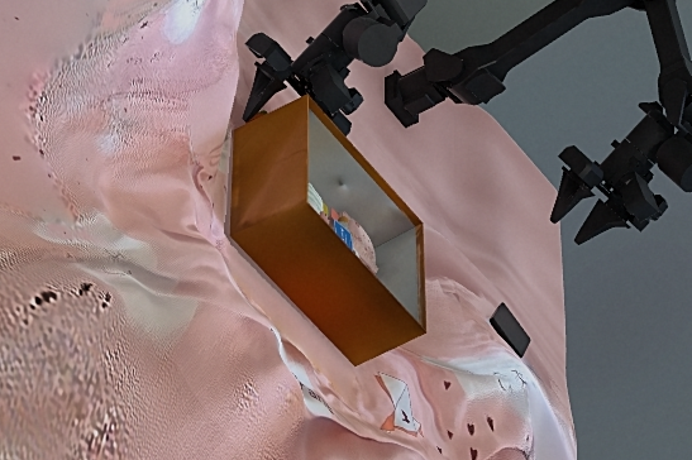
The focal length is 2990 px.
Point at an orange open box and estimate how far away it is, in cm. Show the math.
Pixel: (330, 300)
Edge pixels: (236, 129), (421, 335)
Size in the image = sqrt((421 - 236)^2 + (335 - 129)^2) = 277 px
Physical size ≈ 36.5 cm
Depth = focal length * physical size / size in the image = 2990 * 36.5 / 277 = 394.0 cm
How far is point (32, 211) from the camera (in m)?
3.41
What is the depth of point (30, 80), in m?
3.42
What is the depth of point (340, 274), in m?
3.86
